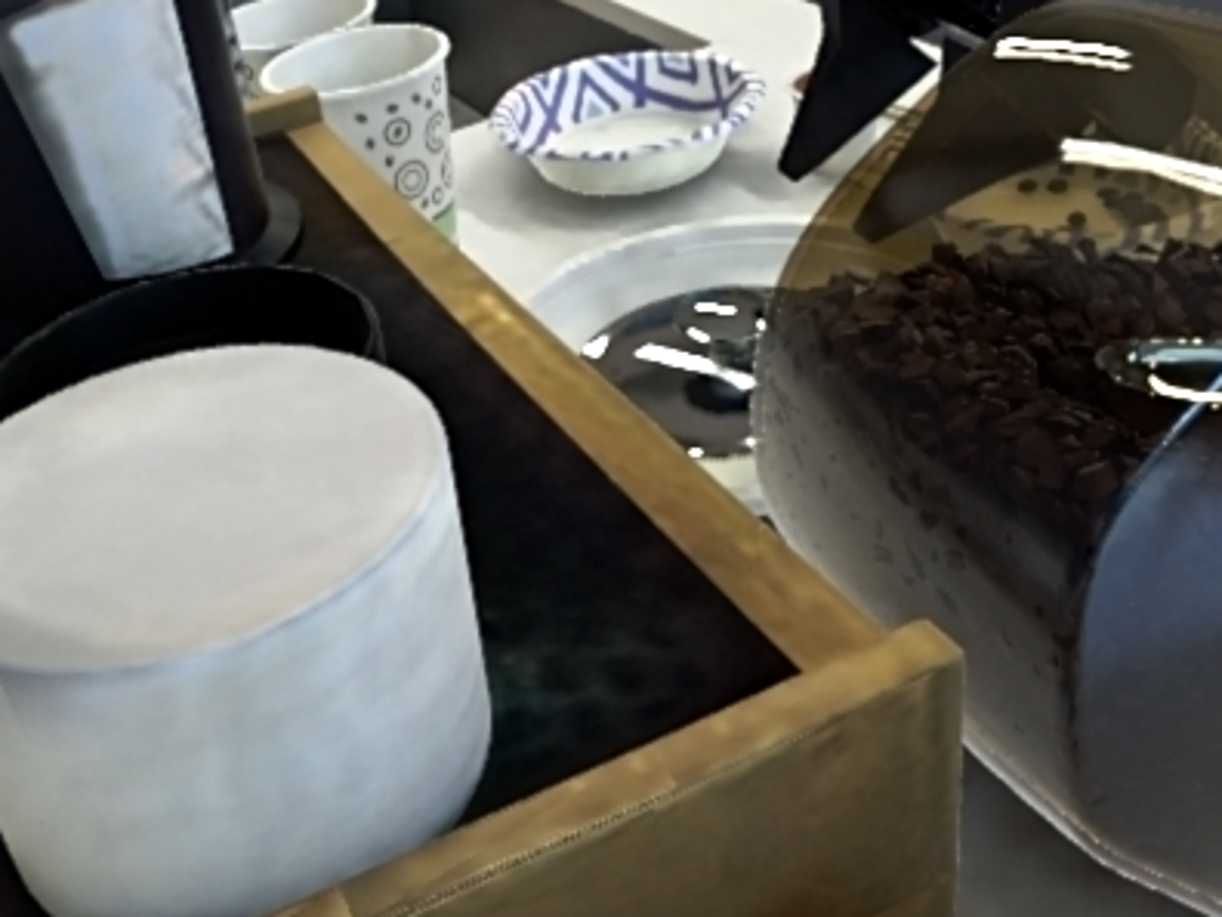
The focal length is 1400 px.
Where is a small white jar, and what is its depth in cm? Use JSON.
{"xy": [183, 594], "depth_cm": 14.0}
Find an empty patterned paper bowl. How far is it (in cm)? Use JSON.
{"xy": [674, 118], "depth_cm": 81.2}
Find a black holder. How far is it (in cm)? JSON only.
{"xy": [94, 91], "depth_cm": 25.9}
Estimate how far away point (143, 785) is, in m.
0.141
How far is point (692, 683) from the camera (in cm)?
17.9
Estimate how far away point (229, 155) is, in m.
0.287
